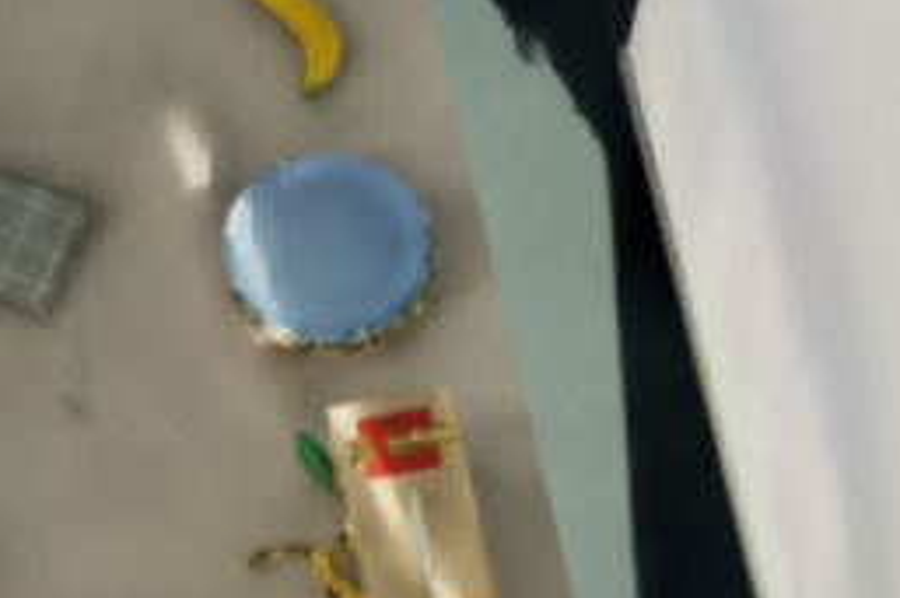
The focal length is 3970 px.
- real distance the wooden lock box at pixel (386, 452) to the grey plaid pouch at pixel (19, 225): 0.46 m
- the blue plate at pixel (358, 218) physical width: 0.19 m
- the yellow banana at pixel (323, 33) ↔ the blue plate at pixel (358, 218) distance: 0.21 m
